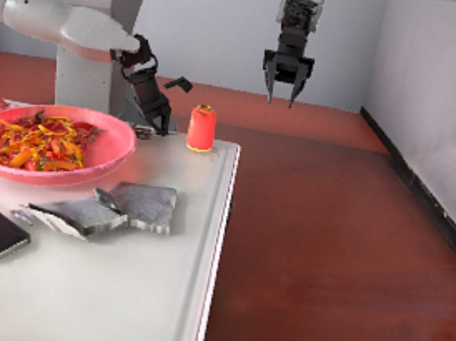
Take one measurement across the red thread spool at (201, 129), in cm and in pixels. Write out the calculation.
Real size ~ 10.8 cm
Edge pixels: (198, 151), (205, 105)
Size in the image = sqrt((205 - 198)**2 + (151 - 105)**2) = 47 px
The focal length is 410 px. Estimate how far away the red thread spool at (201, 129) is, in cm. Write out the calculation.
Distance from the camera = focal length * real size / size in the image = 410 * 10.8 / 47 = 94.2 cm
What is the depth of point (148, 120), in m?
0.925
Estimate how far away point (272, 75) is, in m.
0.791
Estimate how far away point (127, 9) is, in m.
1.114
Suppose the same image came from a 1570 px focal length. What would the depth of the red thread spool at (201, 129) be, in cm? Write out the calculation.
Distance from the camera = focal length * real size / size in the image = 1570 * 10.8 / 47 = 360.8 cm
